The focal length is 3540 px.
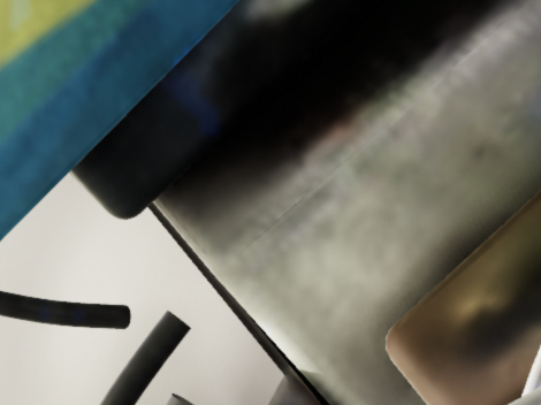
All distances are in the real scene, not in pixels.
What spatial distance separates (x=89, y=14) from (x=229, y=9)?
0.04 meters

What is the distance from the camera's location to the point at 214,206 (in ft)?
1.97

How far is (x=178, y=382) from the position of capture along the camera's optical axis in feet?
2.08

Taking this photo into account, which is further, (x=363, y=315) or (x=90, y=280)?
(x=90, y=280)

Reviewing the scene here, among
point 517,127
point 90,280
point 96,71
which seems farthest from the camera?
point 90,280

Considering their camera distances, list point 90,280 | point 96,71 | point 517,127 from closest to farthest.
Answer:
point 96,71 → point 517,127 → point 90,280

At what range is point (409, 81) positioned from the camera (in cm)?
59.5

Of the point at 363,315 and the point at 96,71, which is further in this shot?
the point at 363,315

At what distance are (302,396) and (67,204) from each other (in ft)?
0.30

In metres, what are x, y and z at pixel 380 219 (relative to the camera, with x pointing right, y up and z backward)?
(0.019, -0.003, -0.600)

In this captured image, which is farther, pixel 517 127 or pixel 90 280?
pixel 90 280

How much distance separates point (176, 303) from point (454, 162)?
0.07m

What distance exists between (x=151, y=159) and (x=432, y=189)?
48 millimetres

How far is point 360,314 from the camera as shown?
0.61m

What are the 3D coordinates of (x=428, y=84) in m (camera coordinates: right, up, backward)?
(0.027, 0.020, -0.593)

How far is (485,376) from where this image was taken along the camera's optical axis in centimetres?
58.0

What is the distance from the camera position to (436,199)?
23.74 inches

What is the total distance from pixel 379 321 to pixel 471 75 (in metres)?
0.05

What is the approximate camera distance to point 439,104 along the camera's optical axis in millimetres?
594

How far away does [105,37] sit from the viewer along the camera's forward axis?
561 mm

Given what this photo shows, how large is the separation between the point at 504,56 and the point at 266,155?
44 millimetres

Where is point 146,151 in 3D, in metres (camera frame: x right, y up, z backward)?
(-0.021, 0.009, -0.603)

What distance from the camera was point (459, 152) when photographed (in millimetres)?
600
